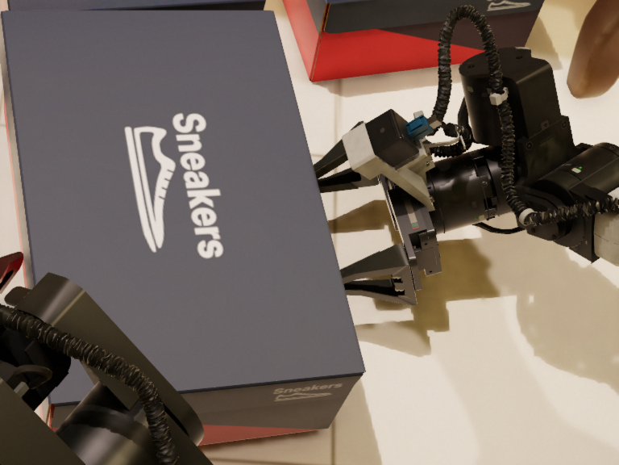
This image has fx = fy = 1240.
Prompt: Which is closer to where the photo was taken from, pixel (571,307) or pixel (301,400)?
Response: Pixel (301,400)

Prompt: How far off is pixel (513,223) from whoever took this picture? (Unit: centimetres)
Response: 110.9 cm

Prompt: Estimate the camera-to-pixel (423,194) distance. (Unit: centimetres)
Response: 95.1 cm

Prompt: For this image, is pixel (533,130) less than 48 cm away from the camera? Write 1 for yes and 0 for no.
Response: 0

